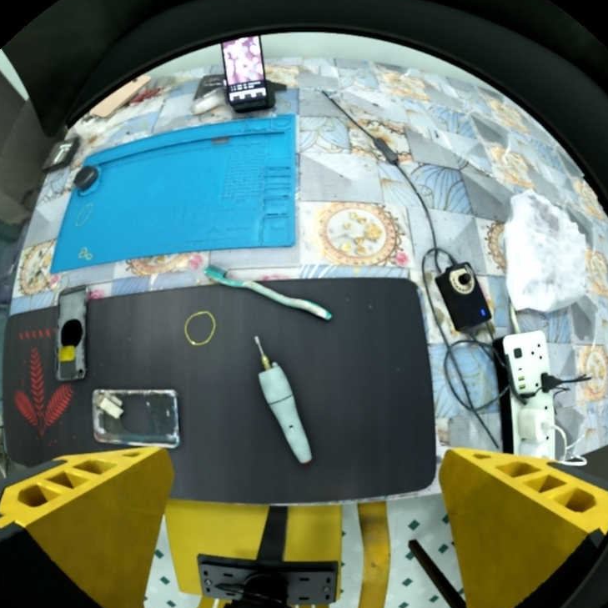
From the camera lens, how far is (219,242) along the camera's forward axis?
0.43 metres

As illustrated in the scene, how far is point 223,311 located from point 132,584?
0.36m

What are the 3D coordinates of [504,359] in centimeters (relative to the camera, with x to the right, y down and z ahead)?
(29.3, 7.0, 35.8)

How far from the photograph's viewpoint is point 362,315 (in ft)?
1.30

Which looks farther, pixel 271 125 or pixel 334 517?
pixel 334 517

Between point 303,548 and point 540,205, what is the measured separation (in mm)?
907

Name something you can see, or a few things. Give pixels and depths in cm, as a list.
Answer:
- smartphone housing (76, 323): 38.9 cm
- phone (239, 80): 44.4 cm
- blue silicone repair mat (173, 175): 46.5 cm
- white plastic bag (554, 268): 36.1 cm

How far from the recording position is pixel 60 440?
33.8 centimetres

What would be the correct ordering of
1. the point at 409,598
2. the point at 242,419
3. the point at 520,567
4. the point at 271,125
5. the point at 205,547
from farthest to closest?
the point at 409,598 > the point at 205,547 > the point at 271,125 > the point at 242,419 > the point at 520,567

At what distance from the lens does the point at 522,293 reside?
14.96 inches

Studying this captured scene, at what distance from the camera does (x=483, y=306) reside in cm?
36.8

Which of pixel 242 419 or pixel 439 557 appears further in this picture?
pixel 439 557

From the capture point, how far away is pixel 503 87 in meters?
0.01

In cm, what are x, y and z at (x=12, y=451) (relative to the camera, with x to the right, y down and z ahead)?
(-57.8, 25.3, 32.3)

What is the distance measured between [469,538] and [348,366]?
1.058 feet

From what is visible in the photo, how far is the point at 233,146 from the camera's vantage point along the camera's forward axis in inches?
18.95

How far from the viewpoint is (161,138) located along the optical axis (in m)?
0.49
